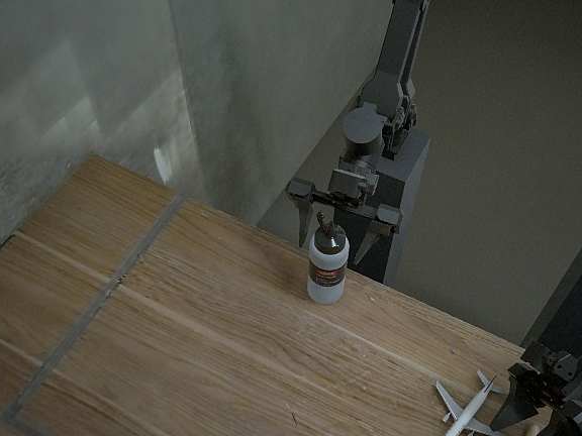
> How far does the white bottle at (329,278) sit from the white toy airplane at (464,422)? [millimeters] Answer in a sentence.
The actual distance between the white toy airplane at (464,422) and the white bottle at (329,278) is close to 292 mm.
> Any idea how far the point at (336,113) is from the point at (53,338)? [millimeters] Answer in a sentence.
In the real scene, the point at (336,113) and the point at (53,338) are separated by 1661 mm, point to point.
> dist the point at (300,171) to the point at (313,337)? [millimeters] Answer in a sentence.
In the real scene, the point at (300,171) and the point at (313,337) are separated by 1388 mm, point to point.
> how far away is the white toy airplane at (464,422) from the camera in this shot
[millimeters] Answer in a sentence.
The white toy airplane at (464,422) is at a depth of 1010 mm.
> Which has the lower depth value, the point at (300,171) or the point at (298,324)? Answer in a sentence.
In the comparison between the point at (300,171) and the point at (298,324), the closer to the camera is the point at (298,324).
